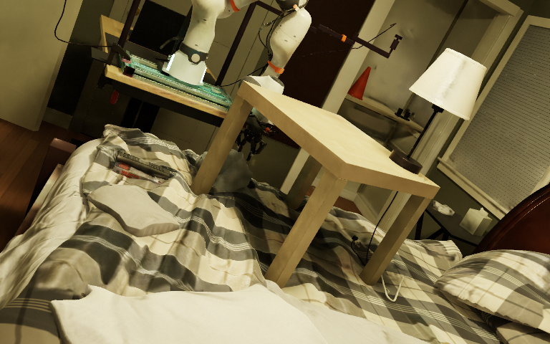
**Depth-wise, point (38,295) or the table lamp at pixel (441,89): which comes first? Answer in a sentence.**
Of point (38,295) and the table lamp at pixel (441,89), the shallower in depth is point (38,295).

**Going by depth from the camera, is the folded cloth at pixel (130,218) the nearer one relative to point (505,239)?**
yes

**Of the black remote control at pixel (144,168) and the plaid pillow at pixel (517,274), which is a longer way from the camera? Answer in a sentence.**
Of the black remote control at pixel (144,168) and the plaid pillow at pixel (517,274), the one with the larger depth is the plaid pillow.

**Which is nearer to the camera, would you say: point (468,236) or point (182,53)? Answer in a sentence.**
Comparing point (468,236) and point (182,53), the smaller distance from the camera belongs to point (182,53).

